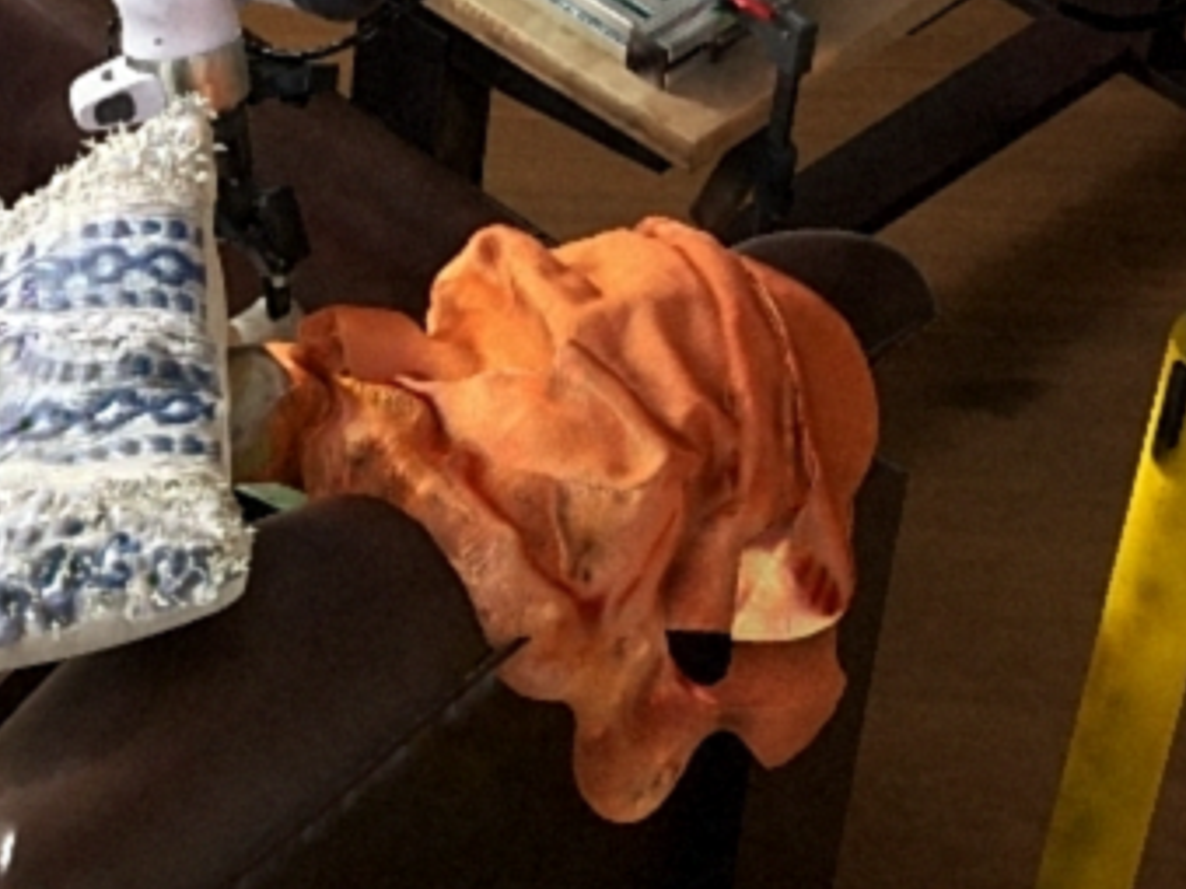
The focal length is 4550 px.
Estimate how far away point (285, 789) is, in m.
2.771
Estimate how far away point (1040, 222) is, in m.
4.444
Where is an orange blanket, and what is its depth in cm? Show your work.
Position in the image: (645, 425)
Edge pixels: (430, 304), (846, 676)
Size in the image = sqrt((846 - 430)^2 + (676 - 304)^2) = 558 px
Real size: about 37.5 cm
Depth = focal length * real size / size in the image = 4550 * 37.5 / 558 = 305.8 cm
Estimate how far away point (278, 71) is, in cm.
335.6
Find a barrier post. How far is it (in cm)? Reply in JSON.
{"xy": [1156, 631], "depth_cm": 291.1}
